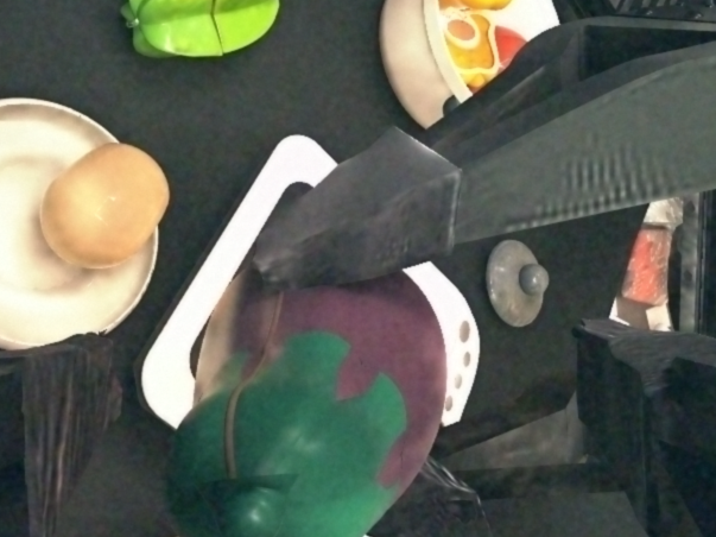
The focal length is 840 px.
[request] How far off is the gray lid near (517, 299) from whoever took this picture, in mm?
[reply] 533 mm
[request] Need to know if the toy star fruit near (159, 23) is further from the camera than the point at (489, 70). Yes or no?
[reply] No
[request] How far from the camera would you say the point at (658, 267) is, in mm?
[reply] 1123 mm
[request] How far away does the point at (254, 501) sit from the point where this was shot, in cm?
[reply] 8.3 cm
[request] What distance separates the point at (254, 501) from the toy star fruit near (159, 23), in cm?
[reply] 32.3 cm
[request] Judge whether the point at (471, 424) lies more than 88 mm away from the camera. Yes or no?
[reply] Yes
